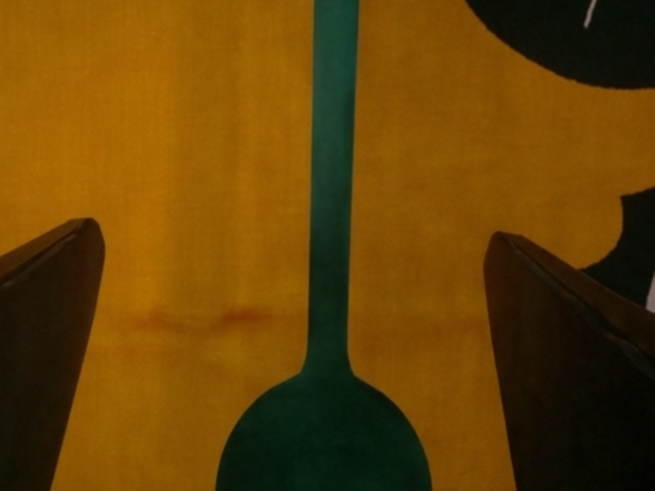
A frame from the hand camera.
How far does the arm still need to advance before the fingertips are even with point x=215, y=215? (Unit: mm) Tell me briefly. Around 83mm forward.
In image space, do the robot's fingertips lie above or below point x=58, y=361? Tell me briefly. The robot's fingertips appear above point x=58, y=361 in the shot.
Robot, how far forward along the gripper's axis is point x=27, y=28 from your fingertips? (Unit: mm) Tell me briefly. 134mm more.
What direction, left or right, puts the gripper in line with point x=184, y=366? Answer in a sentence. For point x=184, y=366, it's left.
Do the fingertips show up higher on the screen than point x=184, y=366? Yes.
